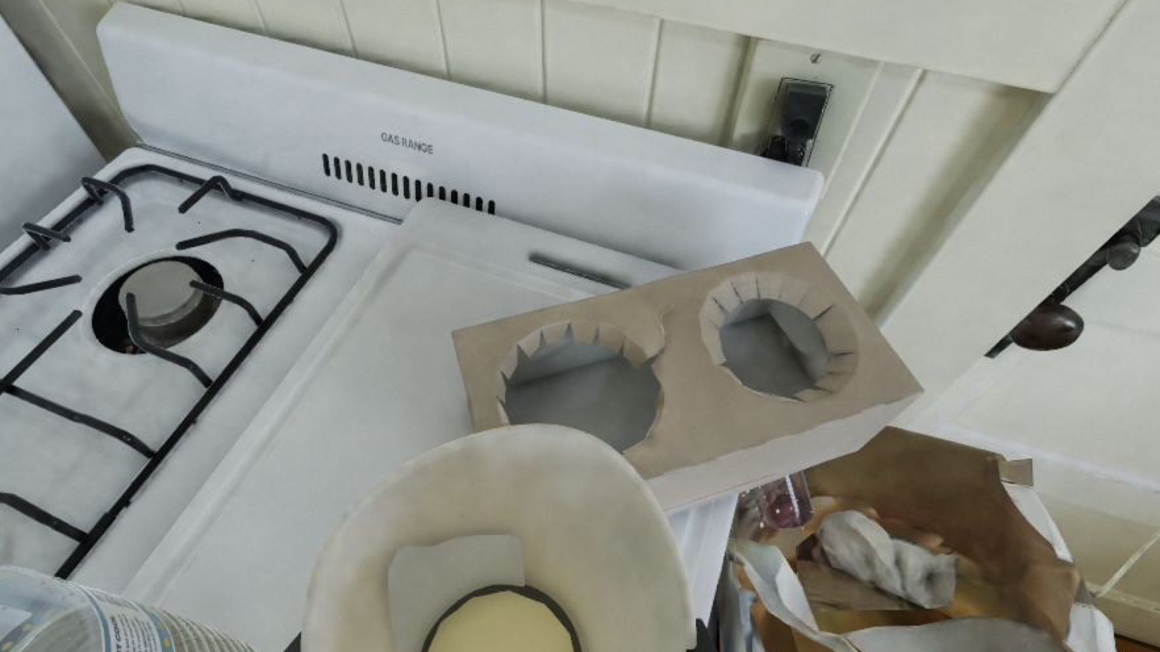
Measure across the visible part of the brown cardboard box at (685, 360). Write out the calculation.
Physical span ≈ 12.2 cm
Edge pixels: (665, 278), (720, 498)
Span in pixels = sqrt((720 - 665)^2 + (498 - 278)^2) = 227 px
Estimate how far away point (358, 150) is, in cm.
50.7
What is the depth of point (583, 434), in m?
0.17
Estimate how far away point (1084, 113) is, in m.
0.35
